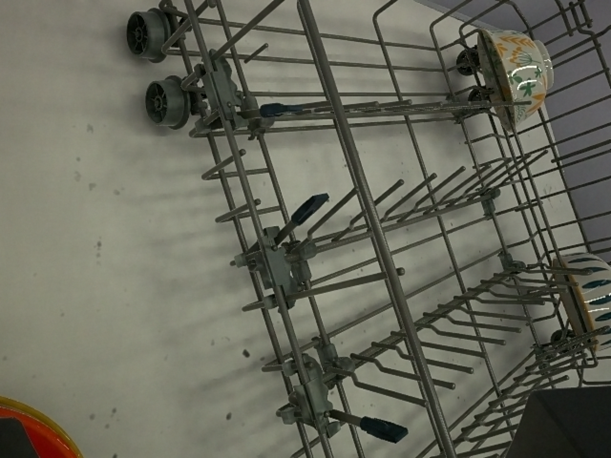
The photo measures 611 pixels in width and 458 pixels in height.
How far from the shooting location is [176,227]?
35.1cm

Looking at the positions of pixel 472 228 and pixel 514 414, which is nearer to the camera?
pixel 514 414

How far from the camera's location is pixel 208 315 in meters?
0.352

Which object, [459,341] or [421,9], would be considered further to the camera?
[421,9]

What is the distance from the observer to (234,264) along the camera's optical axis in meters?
0.322

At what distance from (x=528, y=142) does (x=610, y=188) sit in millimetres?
193

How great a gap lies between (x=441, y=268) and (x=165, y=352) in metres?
0.330

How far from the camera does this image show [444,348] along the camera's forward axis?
360 millimetres

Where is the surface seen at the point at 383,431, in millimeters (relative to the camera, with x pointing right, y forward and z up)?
(40, 268, -105)

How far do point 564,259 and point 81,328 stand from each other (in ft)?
1.634

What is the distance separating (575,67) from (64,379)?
0.926 metres

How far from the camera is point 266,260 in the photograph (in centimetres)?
29.1

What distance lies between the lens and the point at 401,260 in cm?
51.2

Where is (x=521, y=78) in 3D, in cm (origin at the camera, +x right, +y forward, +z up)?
(22.6, 54.3, 15.7)

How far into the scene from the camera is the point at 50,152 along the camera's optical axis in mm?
306

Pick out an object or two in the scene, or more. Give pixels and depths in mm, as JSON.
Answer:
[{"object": "grey wire dish rack", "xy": [164, 28], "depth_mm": 341}]

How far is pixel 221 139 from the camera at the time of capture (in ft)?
1.295

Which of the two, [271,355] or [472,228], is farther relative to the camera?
[472,228]
